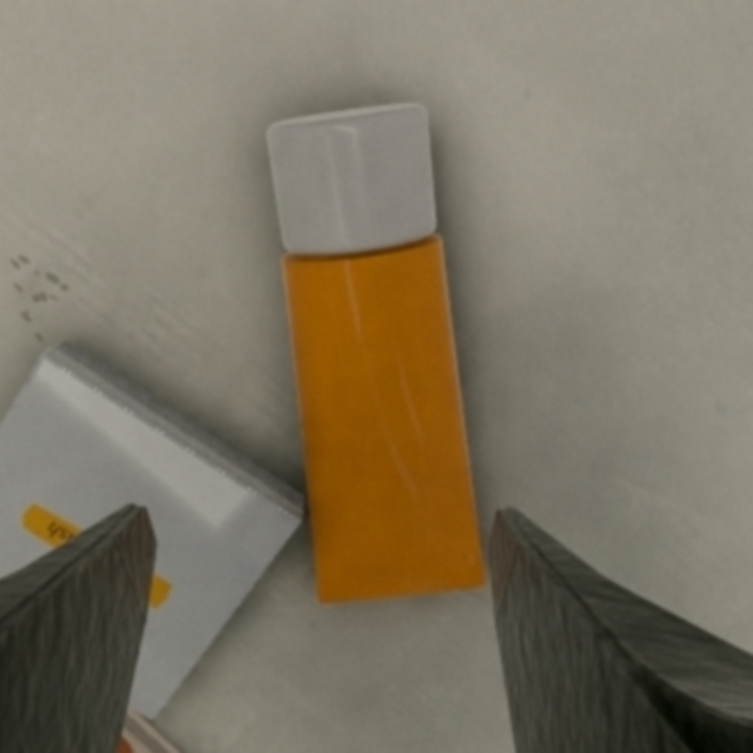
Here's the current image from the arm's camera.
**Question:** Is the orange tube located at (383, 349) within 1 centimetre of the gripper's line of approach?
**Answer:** no

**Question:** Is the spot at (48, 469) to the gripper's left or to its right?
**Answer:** left

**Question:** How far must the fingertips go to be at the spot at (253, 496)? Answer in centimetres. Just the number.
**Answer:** 8.4

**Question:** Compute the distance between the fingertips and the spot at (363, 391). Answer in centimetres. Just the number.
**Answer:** 7.0

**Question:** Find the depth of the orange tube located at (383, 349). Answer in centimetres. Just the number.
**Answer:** 20.3

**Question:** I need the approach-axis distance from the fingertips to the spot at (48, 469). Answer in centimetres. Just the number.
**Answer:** 5.1

